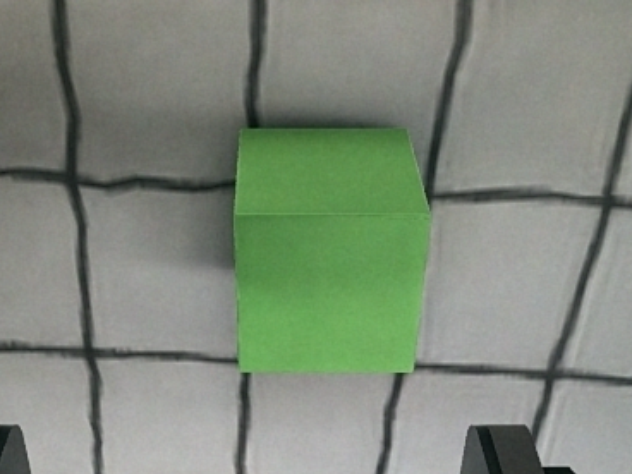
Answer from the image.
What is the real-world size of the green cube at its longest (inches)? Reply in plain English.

About 1.9in, I think.

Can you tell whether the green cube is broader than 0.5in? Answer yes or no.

Yes

